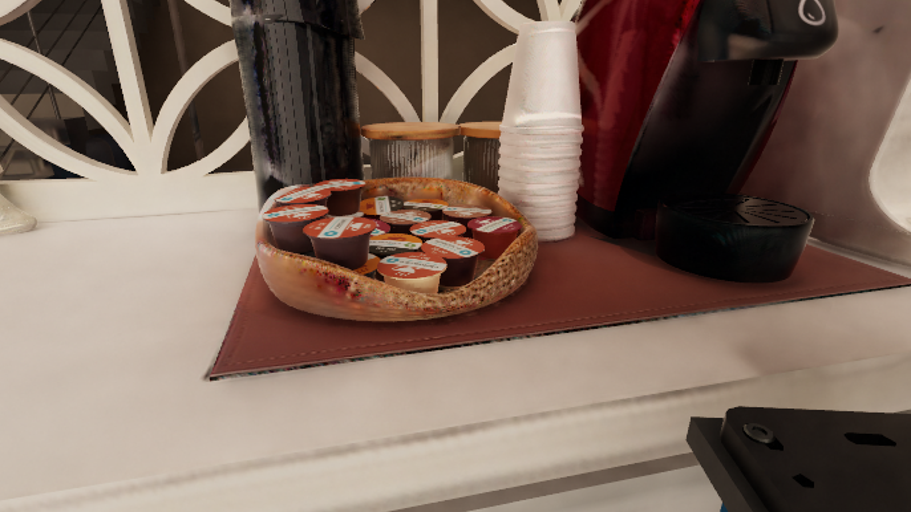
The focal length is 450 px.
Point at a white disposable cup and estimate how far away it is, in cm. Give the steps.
Position in the image: (554, 113)
Endpoints: (541, 21), (541, 134)
Apparent span = 134 - 21 = 113 px
Physical span ≈ 9.1 cm
Depth = focal length · physical span / apparent span = 450 · 9.1 / 113 = 36.2 cm
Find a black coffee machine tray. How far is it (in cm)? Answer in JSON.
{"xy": [761, 224], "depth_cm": 31.9}
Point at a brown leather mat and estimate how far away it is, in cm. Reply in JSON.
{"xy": [616, 292], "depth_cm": 32.2}
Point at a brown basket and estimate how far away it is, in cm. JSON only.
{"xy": [327, 280], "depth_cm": 26.7}
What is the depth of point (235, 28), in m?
0.406
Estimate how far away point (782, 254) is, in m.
0.321
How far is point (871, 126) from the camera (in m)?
0.374
